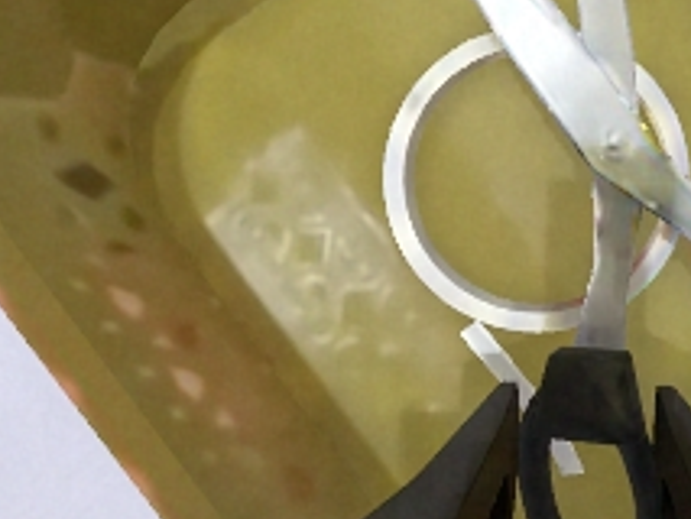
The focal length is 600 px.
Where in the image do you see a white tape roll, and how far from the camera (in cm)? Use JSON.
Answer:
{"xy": [407, 209], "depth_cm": 16.5}

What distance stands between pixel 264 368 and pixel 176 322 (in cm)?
2.7

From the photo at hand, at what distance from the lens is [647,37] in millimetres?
141

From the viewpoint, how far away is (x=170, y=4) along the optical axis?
0.595ft

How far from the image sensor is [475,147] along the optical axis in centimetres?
16.5

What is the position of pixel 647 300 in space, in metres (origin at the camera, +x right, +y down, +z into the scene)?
(0.083, 0.012, 0.153)

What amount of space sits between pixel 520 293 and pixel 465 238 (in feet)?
0.072

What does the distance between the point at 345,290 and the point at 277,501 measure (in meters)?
0.054

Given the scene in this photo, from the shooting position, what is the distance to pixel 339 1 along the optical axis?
17.3 cm

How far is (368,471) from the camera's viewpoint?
190 millimetres

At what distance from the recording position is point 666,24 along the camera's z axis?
5.46 inches

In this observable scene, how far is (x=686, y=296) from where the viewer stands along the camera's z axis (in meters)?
0.149

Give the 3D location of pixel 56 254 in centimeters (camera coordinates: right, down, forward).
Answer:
(-5.3, -0.3, 15.7)

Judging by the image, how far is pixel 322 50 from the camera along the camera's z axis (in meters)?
0.177
